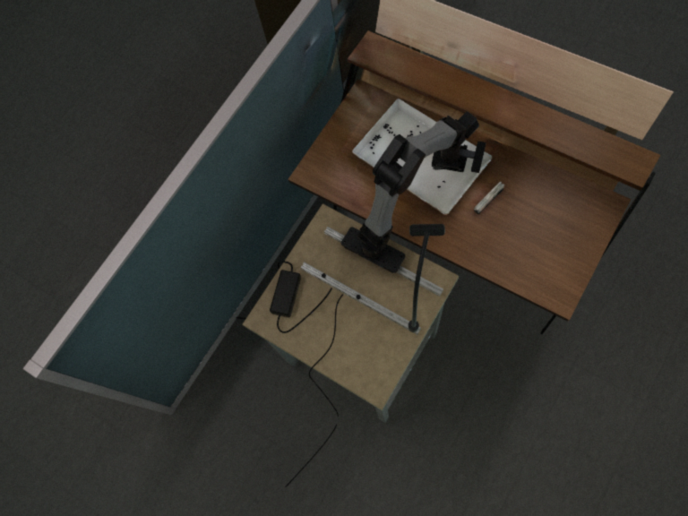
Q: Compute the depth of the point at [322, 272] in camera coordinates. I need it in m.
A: 1.92m
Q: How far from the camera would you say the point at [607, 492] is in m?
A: 2.32m
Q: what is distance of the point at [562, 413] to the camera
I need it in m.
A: 2.43m
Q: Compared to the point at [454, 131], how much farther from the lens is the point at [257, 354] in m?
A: 0.95m
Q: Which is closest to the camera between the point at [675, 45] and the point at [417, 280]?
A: The point at [417, 280]
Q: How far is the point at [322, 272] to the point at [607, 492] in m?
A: 1.42m
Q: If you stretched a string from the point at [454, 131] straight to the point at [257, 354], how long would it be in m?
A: 1.39m
